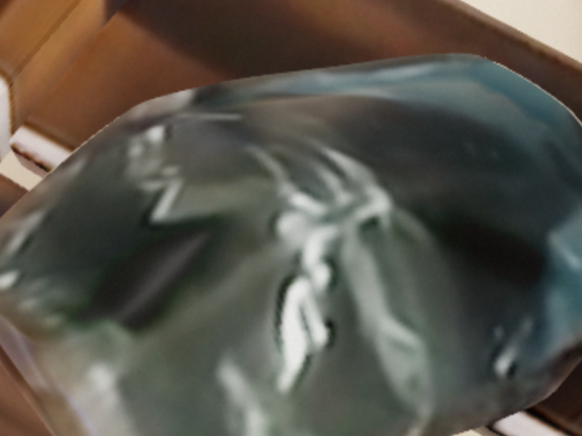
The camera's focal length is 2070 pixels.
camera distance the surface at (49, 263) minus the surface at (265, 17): -11.5 centimetres
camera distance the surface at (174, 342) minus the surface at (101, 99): -13.6 centimetres
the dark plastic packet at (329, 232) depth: 59.5 centimetres
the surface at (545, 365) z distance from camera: 61.8 centimetres
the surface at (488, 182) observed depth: 62.5 centimetres
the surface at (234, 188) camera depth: 60.2 centimetres
